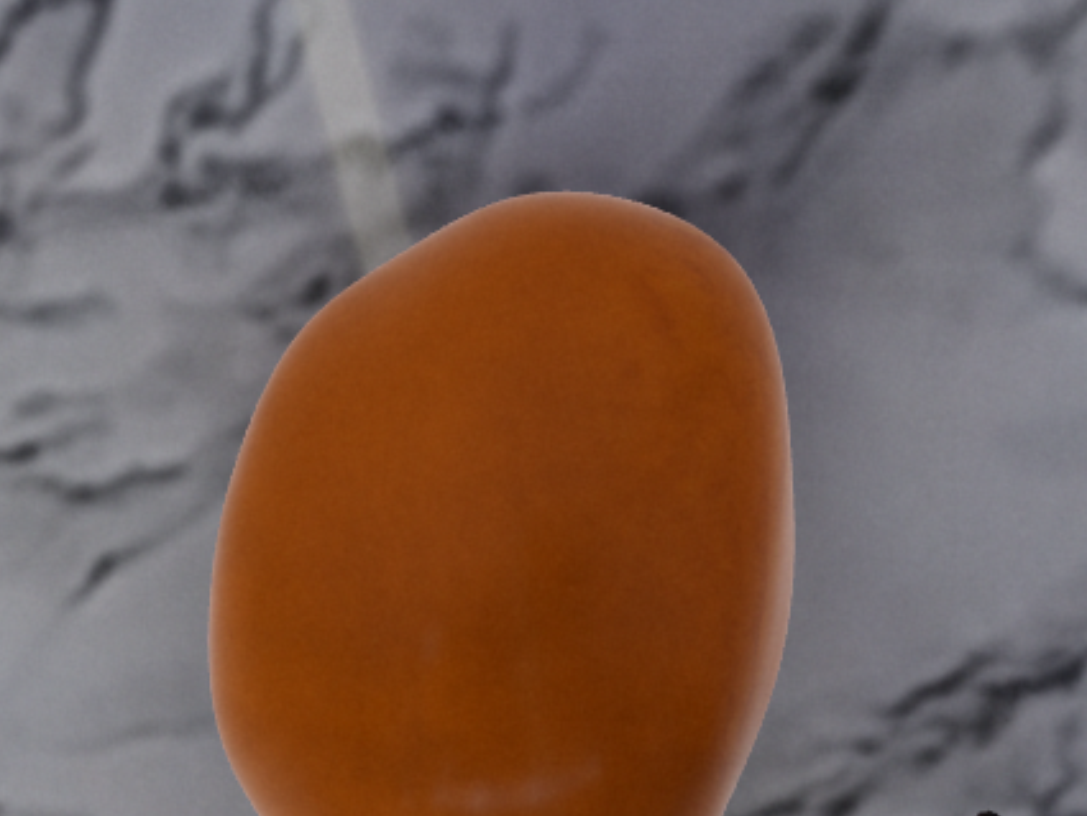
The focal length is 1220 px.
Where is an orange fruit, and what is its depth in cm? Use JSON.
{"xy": [413, 676], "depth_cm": 9.6}
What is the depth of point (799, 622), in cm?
16.5
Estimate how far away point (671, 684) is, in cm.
9.5
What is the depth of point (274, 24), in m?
0.164
